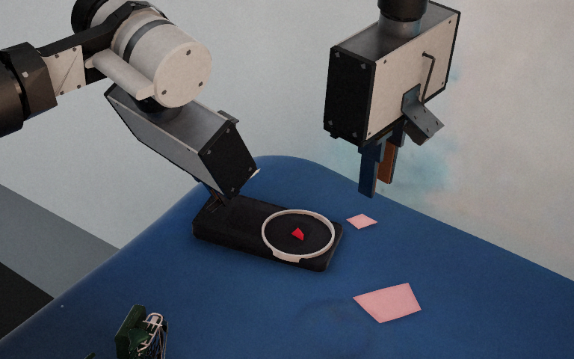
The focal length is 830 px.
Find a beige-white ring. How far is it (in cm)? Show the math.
Pixel: (319, 217)
Edges: (261, 235), (334, 235)
Apparent size = 334 - 261 = 73 px
Real size ≈ 8.3 cm
Depth = focal length * real size / apparent size = 830 * 8.3 / 73 = 94.4 cm
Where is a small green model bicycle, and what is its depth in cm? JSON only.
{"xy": [143, 336], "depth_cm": 71.9}
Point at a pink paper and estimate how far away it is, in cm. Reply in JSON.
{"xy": [402, 304], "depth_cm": 89.3}
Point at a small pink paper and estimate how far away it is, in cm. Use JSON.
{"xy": [359, 219], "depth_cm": 99.6}
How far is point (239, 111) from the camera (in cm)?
158.8
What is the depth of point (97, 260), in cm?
202.7
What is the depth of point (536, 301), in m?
0.91
